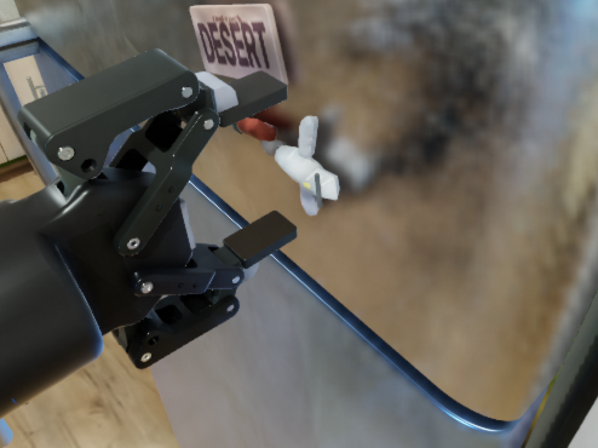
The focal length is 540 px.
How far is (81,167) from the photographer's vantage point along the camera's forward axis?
206 millimetres

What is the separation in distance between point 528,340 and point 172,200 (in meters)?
0.172

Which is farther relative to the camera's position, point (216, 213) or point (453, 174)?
point (216, 213)

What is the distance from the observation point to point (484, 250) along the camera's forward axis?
22.9 centimetres

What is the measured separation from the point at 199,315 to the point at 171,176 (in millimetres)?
99

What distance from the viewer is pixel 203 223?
19.98 inches

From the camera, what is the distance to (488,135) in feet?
0.642

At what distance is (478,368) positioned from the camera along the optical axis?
11.00 inches

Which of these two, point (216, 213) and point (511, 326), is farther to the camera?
point (216, 213)

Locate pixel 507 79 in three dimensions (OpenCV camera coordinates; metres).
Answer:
(0.073, -0.050, 0.177)

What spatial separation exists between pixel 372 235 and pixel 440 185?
0.070 m

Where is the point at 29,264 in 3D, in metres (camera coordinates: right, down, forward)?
(-0.092, 0.013, 0.204)

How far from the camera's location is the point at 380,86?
231 millimetres

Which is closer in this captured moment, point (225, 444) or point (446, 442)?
point (446, 442)

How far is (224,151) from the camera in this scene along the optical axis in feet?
1.303

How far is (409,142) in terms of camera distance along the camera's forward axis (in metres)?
0.233

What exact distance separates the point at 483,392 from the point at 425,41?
0.625ft
